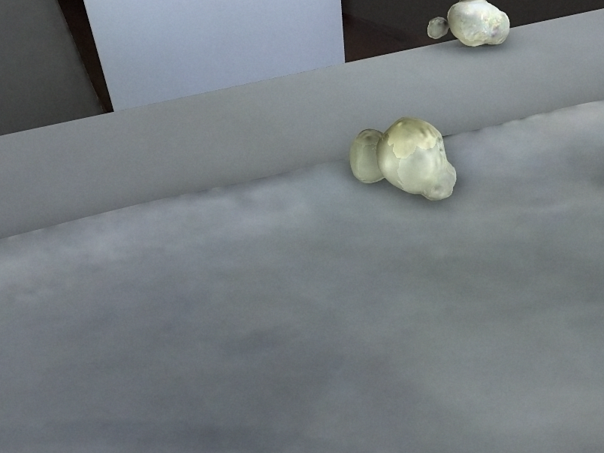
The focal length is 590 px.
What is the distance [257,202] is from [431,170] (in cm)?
3.2

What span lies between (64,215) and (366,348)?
75mm

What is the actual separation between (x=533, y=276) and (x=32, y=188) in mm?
108

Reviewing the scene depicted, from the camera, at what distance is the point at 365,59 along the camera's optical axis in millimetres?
203

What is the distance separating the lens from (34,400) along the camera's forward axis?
0.075m

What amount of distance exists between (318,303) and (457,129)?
0.075 m

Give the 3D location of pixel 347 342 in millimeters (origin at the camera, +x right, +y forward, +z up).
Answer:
(6, 77, -15)

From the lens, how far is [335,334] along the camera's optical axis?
0.258 ft

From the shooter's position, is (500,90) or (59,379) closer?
(59,379)

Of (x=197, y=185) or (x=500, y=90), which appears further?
(x=500, y=90)

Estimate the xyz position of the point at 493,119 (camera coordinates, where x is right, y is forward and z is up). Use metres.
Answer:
(0.048, 0.144, 0.027)

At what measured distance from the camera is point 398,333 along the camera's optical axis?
3.05 inches

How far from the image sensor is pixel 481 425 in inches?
2.47

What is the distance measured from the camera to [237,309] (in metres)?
0.086

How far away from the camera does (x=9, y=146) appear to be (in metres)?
0.161

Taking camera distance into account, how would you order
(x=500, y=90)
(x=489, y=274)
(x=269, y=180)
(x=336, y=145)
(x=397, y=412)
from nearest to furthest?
(x=397, y=412)
(x=489, y=274)
(x=269, y=180)
(x=336, y=145)
(x=500, y=90)

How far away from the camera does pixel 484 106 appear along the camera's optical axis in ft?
0.501

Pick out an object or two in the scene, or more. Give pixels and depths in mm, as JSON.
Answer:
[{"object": "white popcorn", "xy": [475, 30], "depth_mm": 195}]
